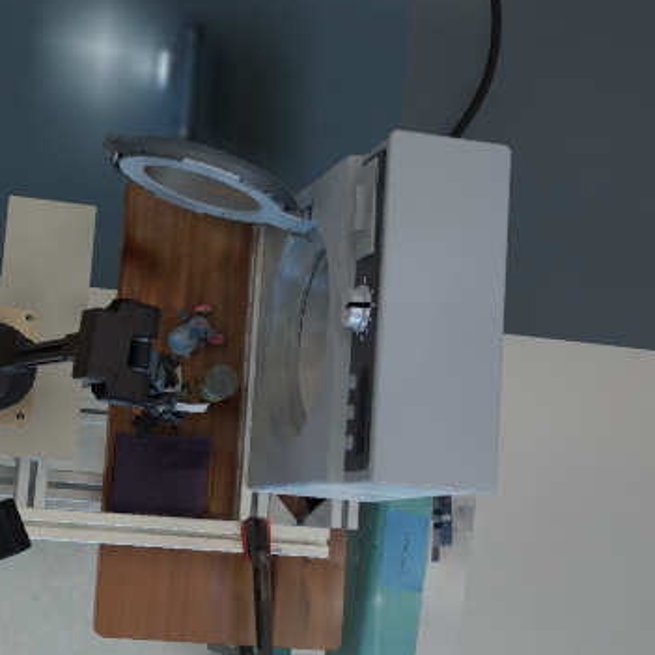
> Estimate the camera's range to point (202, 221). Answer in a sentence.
The camera is 1.91 meters from point (202, 221).
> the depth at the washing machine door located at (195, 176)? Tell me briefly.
Depth: 1.65 meters.
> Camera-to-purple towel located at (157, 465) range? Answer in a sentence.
That's 1.84 meters.
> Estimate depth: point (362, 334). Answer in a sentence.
Point (362, 334) sits about 1.51 meters away.
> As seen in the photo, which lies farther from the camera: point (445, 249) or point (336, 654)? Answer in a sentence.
Point (336, 654) is the farther one.
